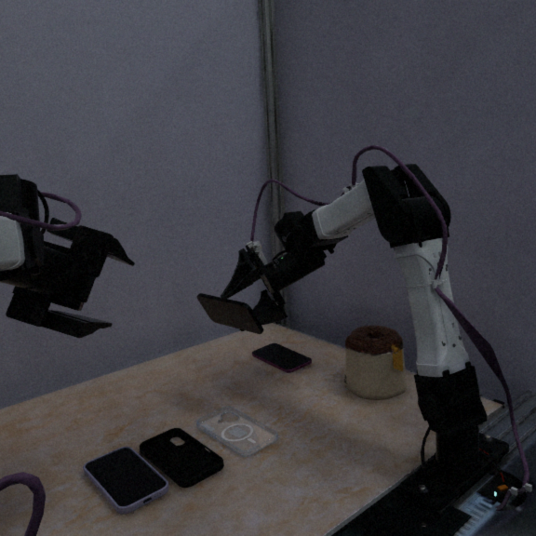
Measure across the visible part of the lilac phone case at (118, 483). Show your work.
Real span: about 8.2 cm
Opposite edges: (104, 496), (145, 461)
Span in pixels = sqrt((145 - 104)^2 + (496 - 461)^2) = 54 px
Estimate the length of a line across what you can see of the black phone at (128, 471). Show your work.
Real span: about 7.3 cm
Opposite edges: (107, 491), (142, 460)
Span in pixels = sqrt((142 - 107)^2 + (491 - 460)^2) = 47 px
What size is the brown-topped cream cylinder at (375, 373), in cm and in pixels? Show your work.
Real span: about 14.9 cm
Opposite edges: (375, 325), (375, 399)
Span in pixels = 399 - 325 = 74 px
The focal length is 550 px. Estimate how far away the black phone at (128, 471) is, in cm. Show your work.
Distance = focal length * real span / span in pixels = 550 * 7.3 / 47 = 85.4 cm
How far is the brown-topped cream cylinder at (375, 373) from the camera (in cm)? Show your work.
Distance = focal length * real span / span in pixels = 550 * 14.9 / 74 = 110.7 cm
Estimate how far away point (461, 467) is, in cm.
78.4
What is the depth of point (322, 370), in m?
1.190
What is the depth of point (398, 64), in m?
1.146
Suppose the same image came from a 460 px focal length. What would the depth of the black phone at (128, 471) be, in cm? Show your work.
Distance = focal length * real span / span in pixels = 460 * 7.3 / 47 = 71.4 cm
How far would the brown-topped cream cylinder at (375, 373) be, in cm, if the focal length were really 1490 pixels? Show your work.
Distance = focal length * real span / span in pixels = 1490 * 14.9 / 74 = 300.0 cm
